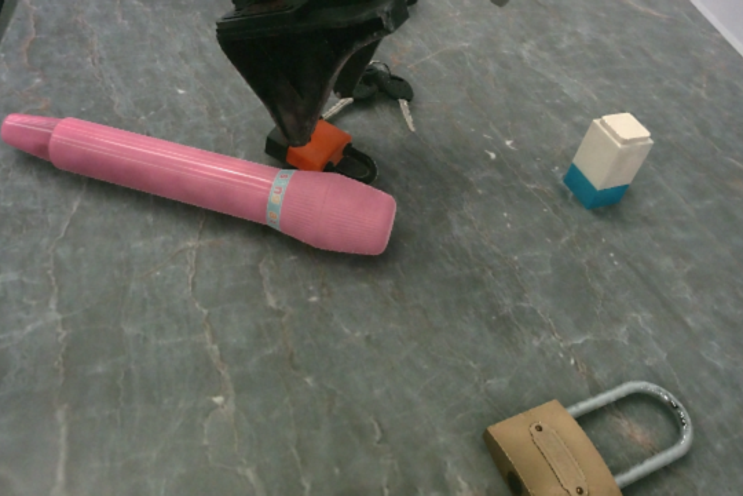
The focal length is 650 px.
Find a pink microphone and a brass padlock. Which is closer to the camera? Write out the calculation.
Pink microphone: pixel (132, 163), depth ≈ 37.1 cm
Brass padlock: pixel (544, 448), depth ≈ 31.2 cm
Depths: 31.2 < 37.1
Answer: brass padlock
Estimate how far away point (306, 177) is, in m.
0.371
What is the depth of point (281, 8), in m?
0.320
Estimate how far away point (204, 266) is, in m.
0.367
